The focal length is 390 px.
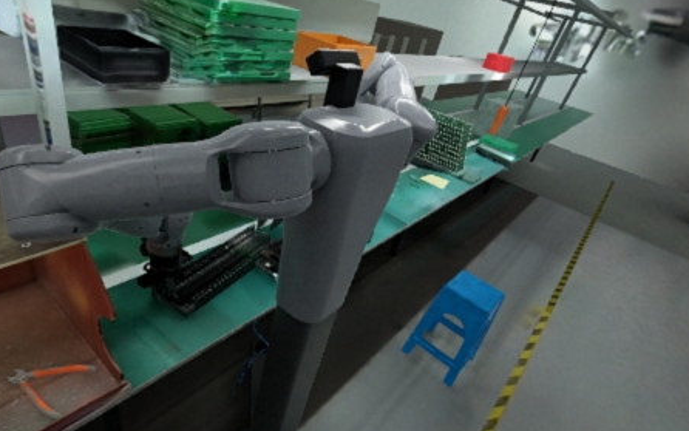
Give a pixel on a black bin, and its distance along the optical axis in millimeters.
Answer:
(102,67), 741 millimeters

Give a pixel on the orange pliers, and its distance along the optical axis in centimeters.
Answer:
(36, 400), 62.1 centimeters

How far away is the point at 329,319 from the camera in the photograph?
0.880 metres

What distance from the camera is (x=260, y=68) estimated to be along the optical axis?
1083mm

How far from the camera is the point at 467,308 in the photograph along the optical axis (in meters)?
1.784

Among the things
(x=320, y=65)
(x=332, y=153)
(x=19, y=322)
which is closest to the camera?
(x=332, y=153)

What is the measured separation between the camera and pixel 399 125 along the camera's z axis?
681 millimetres

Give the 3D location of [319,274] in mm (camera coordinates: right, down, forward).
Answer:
(-50, 111, 723)

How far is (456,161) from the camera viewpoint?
7.593ft

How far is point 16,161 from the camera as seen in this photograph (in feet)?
1.383

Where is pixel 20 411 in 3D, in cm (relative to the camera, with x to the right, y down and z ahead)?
(-57.2, 34.6, 61.0)

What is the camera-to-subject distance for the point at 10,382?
2.112 feet

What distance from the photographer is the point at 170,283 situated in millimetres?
897

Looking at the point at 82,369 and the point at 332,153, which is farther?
the point at 82,369

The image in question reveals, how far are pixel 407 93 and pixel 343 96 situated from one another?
11.47 inches

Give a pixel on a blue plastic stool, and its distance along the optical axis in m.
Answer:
[471, 295], 1.802 m

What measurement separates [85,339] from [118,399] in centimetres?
16.1

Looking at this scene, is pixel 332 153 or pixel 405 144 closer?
pixel 332 153

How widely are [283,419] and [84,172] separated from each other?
0.804 metres

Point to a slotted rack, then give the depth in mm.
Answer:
(218, 272), 1039 mm

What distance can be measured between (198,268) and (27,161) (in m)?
0.643
